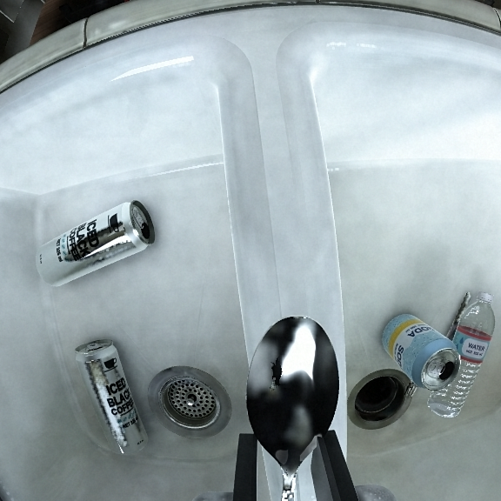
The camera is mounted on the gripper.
Q: how far the sink strainer near <187, 408> from gripper fingers
A: 13.3 inches.
Q: Need the left-right offset of the can near <110, 414> wrt the fingertips.
A: 7.9 inches to the left.
Q: Do we move right or left to line up with the light blue can near <420, 352>?
A: Right.
